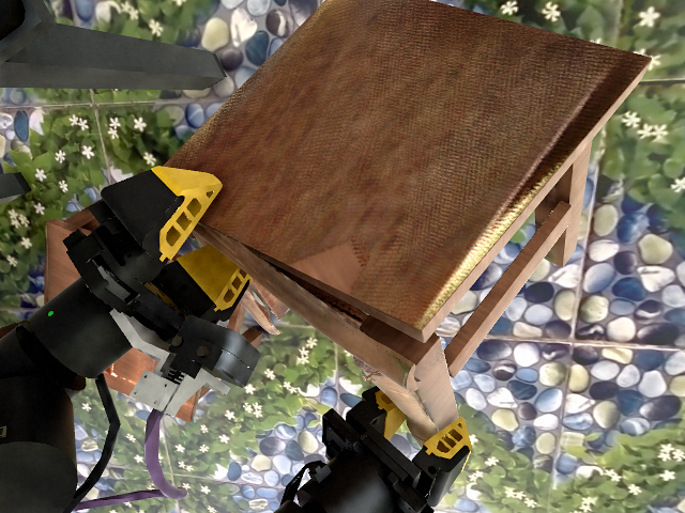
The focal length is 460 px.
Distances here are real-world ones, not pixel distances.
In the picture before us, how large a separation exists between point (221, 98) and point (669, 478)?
1.020 meters

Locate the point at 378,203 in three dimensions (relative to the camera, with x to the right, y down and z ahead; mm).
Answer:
(21, -31, 267)

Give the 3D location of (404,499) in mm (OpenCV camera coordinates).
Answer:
(43, 169, 315)

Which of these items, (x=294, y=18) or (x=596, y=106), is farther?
(x=294, y=18)

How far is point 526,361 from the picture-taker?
0.790 metres

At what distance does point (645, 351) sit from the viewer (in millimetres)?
744

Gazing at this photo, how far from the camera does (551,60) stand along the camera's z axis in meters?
0.286

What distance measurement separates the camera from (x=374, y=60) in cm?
33.2

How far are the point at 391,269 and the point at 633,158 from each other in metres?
0.586

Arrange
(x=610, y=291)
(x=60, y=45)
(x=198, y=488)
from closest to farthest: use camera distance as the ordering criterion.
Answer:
1. (x=60, y=45)
2. (x=610, y=291)
3. (x=198, y=488)

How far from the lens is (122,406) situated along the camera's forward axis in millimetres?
1012

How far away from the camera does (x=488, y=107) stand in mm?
281

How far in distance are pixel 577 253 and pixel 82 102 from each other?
86.1cm

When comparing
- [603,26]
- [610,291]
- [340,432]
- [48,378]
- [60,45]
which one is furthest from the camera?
[610,291]

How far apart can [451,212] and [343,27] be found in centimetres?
20.1

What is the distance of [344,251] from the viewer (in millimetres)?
256

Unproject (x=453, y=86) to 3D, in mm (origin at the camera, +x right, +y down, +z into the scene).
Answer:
(72, -112, 298)

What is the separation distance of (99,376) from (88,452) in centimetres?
98.6

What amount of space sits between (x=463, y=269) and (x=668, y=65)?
592 mm

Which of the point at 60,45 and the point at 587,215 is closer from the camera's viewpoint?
the point at 60,45

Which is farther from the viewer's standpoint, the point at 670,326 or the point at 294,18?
the point at 670,326

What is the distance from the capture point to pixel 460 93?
0.961ft

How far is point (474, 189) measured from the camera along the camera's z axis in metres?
0.254
